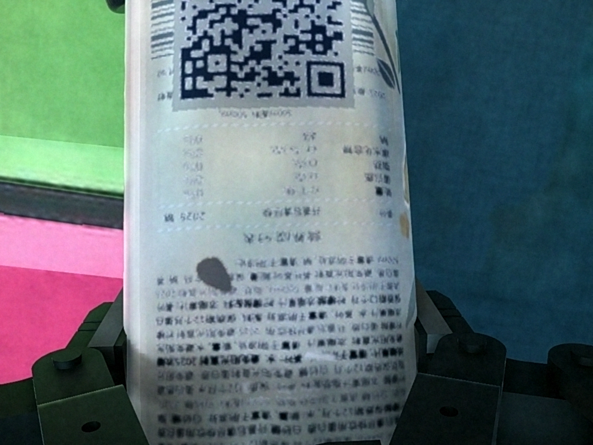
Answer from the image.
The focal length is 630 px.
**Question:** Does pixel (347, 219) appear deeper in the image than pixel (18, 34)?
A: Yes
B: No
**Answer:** B

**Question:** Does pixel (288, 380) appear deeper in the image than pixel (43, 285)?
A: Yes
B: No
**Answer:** B

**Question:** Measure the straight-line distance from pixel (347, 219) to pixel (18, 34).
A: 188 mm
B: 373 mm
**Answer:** A

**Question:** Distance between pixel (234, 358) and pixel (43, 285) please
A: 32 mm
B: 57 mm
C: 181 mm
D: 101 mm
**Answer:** C

